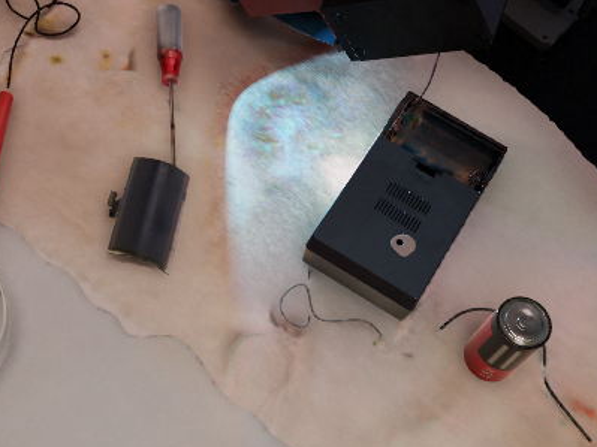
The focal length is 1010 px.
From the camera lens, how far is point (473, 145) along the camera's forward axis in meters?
0.650

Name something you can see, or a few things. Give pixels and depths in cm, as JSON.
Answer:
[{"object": "small screwdriver", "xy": [169, 41], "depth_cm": 65.6}, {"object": "dark grey rectangular box", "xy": [404, 219], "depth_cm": 60.5}]

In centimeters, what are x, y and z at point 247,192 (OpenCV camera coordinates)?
(-3.2, -2.0, 63.3)

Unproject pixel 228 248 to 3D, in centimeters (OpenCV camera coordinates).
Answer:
(-4.3, 1.6, 61.3)

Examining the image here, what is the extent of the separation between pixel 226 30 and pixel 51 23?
11.7 cm

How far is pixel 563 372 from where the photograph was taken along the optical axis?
613 mm

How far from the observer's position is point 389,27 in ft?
1.858

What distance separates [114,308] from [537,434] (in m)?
0.258

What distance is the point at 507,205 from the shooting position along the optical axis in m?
0.660

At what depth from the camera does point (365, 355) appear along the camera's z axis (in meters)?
0.596

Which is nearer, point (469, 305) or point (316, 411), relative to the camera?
point (316, 411)

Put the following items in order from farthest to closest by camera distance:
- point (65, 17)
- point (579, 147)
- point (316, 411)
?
point (579, 147), point (65, 17), point (316, 411)

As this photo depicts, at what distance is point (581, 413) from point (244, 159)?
25.7cm

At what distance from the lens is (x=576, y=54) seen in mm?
1332

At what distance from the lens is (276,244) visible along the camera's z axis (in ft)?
2.034

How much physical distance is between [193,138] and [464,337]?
8.27 inches

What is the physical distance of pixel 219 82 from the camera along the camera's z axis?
2.189 feet
